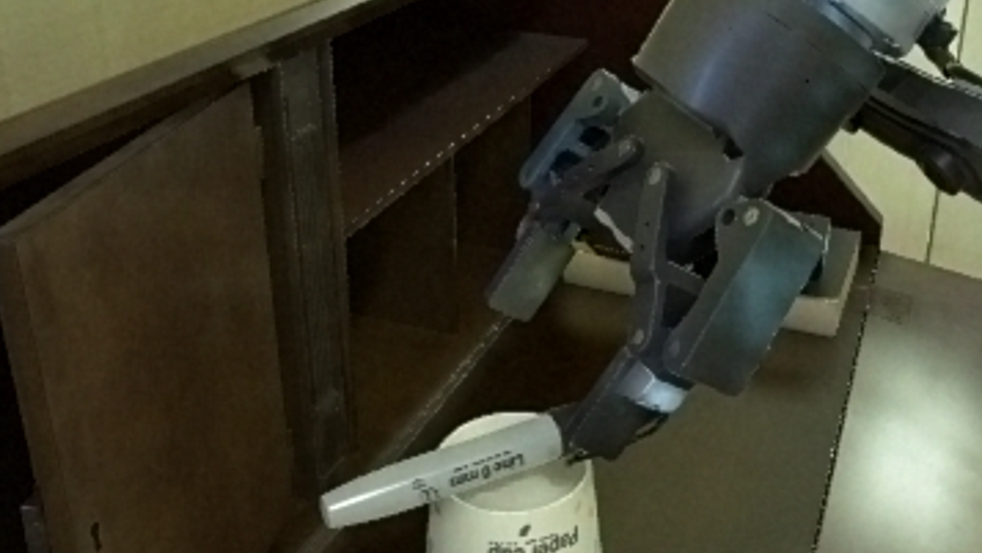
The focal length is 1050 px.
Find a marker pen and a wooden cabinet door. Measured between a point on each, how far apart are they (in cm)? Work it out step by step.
Marker pen: pixel (521, 441), depth ≈ 38.1 cm
Wooden cabinet door: pixel (105, 364), depth ≈ 35.0 cm
Offset in the image plane ≈ 14.0 cm
Depth offset = 38.1 − 35.0 = 3.1 cm
Distance = √(offset in the image plane² + depth offset²) = √(14.0² + 3.1²) = 14.3 cm
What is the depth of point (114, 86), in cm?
35.1
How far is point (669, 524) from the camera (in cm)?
52.4
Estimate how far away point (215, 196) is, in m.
0.42
